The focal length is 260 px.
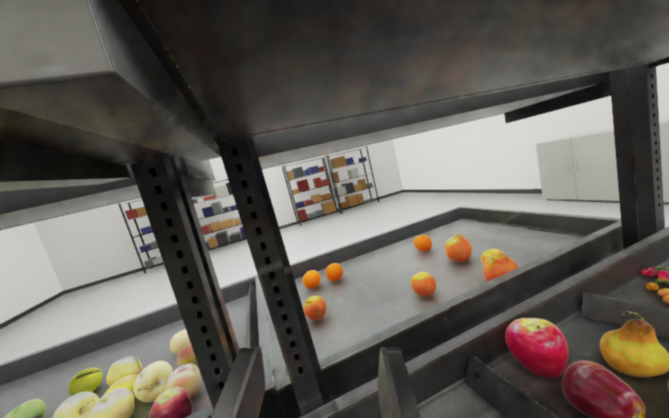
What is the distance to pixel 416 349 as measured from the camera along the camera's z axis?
59.7 cm

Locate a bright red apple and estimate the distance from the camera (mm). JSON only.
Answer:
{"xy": [524, 344], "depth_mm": 461}

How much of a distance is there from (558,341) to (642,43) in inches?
19.29

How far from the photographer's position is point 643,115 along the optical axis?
0.683m

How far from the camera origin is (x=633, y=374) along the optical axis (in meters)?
0.423

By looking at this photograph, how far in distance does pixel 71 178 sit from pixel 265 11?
0.247 metres

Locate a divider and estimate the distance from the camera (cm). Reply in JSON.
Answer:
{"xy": [503, 402], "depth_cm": 42.5}

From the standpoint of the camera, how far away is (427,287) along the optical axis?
0.778m

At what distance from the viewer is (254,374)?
0.271 ft

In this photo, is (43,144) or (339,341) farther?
(339,341)

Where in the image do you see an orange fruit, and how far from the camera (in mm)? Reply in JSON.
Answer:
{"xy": [316, 309], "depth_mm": 804}

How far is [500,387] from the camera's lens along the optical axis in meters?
0.434

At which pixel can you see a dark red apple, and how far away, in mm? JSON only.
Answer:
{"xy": [604, 385], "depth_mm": 364}

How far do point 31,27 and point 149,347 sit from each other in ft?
3.887

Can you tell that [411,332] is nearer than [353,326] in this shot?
Yes

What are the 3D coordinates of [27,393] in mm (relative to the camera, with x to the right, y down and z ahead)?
(-999, 600, 832)

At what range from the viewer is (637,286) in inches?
24.92

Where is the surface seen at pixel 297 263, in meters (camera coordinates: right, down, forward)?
(-0.177, 0.260, 1.222)

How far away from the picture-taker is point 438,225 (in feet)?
4.773

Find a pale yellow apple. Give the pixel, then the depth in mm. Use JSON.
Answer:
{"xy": [118, 401], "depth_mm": 581}

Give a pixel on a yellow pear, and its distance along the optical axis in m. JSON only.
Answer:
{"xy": [642, 357], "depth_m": 0.411}

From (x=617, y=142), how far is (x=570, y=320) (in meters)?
0.572

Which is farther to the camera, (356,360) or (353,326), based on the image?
(353,326)
